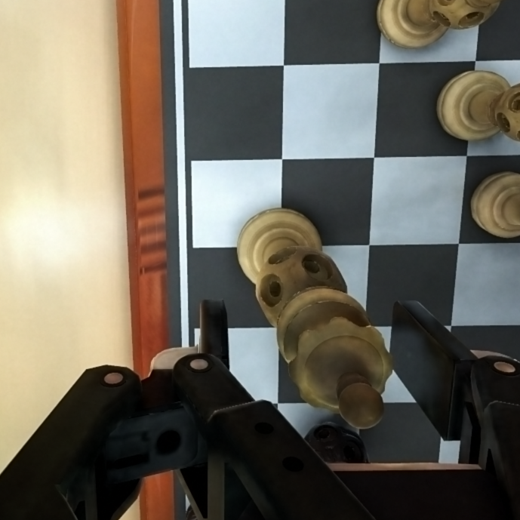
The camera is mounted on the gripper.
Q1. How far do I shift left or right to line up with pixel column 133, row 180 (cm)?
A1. 6.2 centimeters to the left to line up with pixel column 133, row 180.

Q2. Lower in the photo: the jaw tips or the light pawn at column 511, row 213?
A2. The jaw tips are lower in the photo.

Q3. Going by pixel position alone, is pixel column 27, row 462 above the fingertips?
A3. No.

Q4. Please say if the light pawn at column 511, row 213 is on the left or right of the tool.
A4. I'm going with right.

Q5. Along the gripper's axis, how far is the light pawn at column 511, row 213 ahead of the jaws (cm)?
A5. That'd be 5.7 centimeters.

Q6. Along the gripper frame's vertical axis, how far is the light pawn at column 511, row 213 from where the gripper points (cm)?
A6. The gripper's vertical error to the light pawn at column 511, row 213, expressed in its own frame, is 2.2 centimeters up.

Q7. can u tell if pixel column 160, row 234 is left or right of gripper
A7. It's left for pixel column 160, row 234.

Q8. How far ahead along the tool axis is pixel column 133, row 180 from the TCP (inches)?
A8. 3.0 inches from the fingertips.

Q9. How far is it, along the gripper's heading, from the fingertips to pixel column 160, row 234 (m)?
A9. Roughly 0.075 meters.

